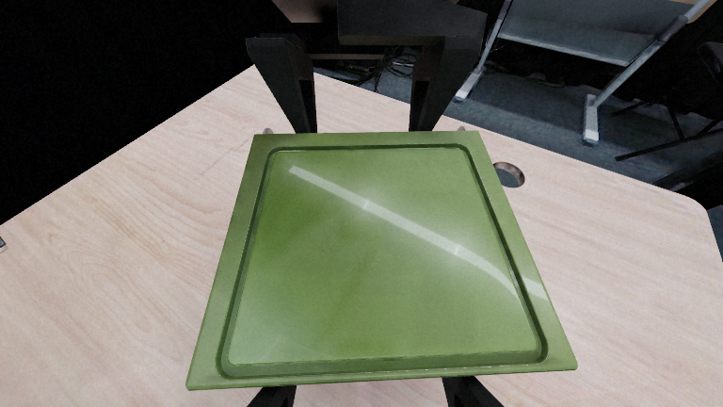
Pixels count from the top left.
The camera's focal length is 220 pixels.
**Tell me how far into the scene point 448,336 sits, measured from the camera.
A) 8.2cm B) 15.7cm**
A)

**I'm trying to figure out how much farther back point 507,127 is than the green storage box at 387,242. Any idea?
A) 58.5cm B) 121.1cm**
B)

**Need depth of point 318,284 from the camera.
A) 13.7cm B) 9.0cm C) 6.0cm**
B)

